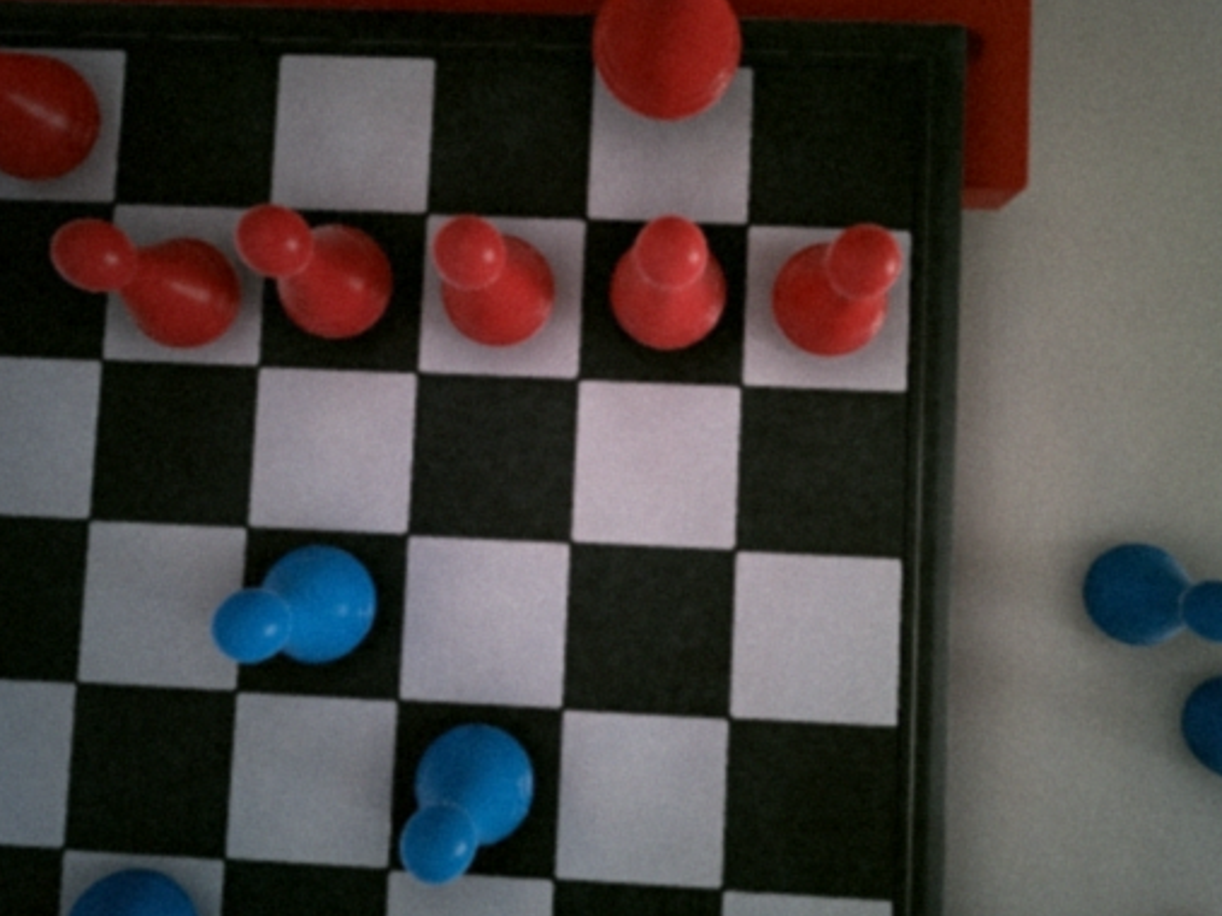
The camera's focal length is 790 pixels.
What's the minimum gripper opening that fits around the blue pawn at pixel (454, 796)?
around 0.013m

